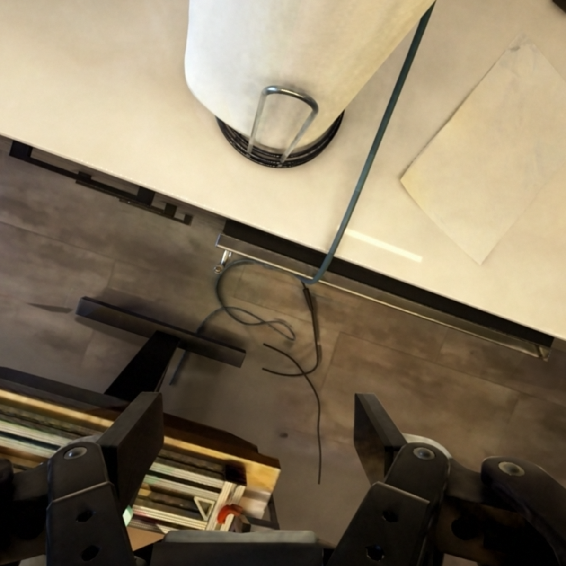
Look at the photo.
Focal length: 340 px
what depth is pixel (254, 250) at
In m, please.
0.507 m
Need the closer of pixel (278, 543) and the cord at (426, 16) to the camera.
pixel (278, 543)
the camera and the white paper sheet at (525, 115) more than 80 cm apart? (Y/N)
N
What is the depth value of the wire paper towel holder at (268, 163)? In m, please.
0.425 m
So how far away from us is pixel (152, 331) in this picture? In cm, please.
119.4 cm
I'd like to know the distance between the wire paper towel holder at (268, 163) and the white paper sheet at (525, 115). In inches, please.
15.0 in
